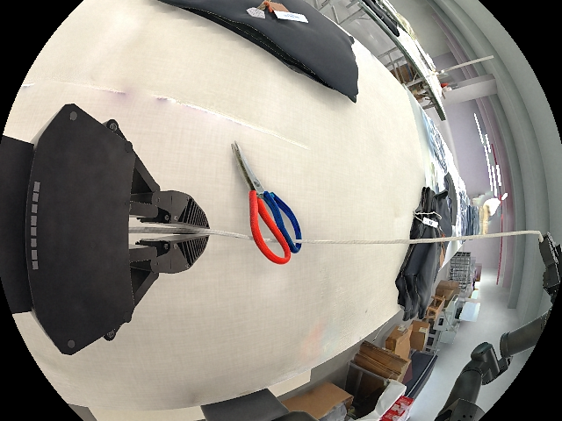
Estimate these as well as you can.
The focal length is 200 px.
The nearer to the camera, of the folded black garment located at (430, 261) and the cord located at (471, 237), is the cord.
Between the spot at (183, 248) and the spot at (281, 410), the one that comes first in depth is the spot at (183, 248).
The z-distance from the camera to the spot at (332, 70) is 380 millimeters.
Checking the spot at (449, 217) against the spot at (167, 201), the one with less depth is the spot at (167, 201).
